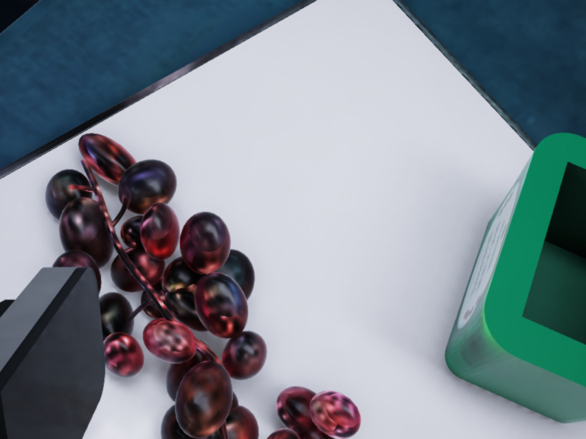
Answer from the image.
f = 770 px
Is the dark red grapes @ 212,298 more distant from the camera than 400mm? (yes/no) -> no
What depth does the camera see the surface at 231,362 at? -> approx. 250mm
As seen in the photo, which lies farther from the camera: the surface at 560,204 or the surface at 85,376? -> the surface at 560,204
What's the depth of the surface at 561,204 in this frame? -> approx. 283mm
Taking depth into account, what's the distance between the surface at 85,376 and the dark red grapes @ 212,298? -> approx. 132mm
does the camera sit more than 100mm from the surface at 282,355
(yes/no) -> yes
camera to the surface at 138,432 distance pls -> approx. 266mm
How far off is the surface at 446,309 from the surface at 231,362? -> approx. 94mm
